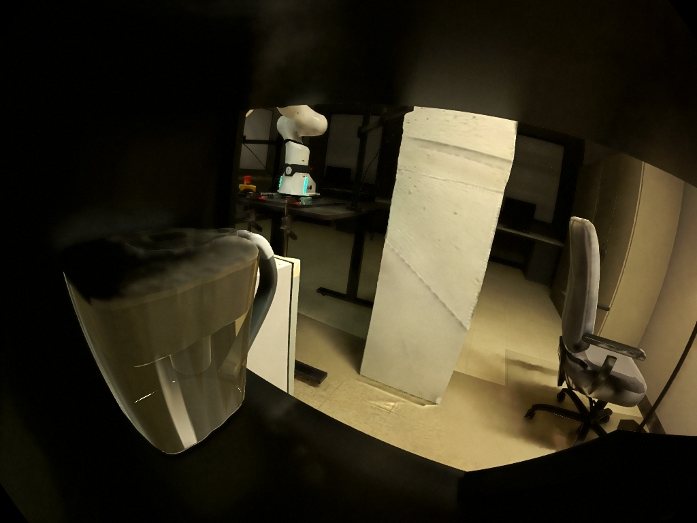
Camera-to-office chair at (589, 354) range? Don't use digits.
Nine hundred thirteen millimetres.
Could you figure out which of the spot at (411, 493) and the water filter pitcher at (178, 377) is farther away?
The spot at (411, 493).
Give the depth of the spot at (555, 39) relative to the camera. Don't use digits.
Sixty-eight millimetres.
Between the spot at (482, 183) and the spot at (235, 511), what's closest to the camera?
The spot at (235, 511).
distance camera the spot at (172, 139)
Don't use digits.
Two hundred eighty-three millimetres.
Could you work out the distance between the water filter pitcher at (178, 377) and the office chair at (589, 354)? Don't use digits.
One thousand four hundred sixty-one millimetres.
